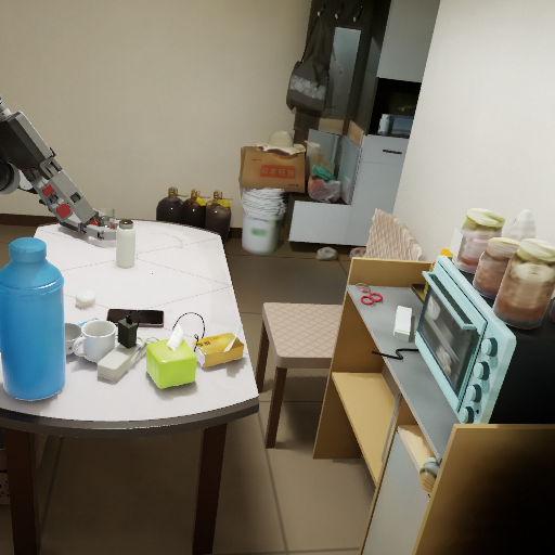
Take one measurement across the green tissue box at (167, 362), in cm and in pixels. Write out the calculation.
Physical size ≈ 13.7 cm
Endpoints: (146, 365), (197, 360)
Apparent size = √((197 - 146)² + (365 - 360)²) = 51 px
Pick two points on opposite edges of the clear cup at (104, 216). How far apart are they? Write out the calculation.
Physical size ≈ 7.9 cm
Endpoints: (104, 208), (104, 229)
Apparent size = 229 - 208 = 21 px
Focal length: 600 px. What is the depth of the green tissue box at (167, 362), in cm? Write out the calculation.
Distance = focal length × physical size / apparent size = 600 × 13.7 / 51 = 161.2 cm
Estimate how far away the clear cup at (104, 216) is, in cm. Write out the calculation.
Distance = focal length × physical size / apparent size = 600 × 7.9 / 21 = 225.7 cm
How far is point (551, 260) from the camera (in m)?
1.217
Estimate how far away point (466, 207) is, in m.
2.144
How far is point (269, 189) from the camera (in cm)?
397.3
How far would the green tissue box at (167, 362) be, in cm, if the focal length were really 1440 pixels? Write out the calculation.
Distance = focal length × physical size / apparent size = 1440 × 13.7 / 51 = 386.8 cm
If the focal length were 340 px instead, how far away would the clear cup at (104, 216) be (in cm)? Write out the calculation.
Distance = focal length × physical size / apparent size = 340 × 7.9 / 21 = 127.9 cm
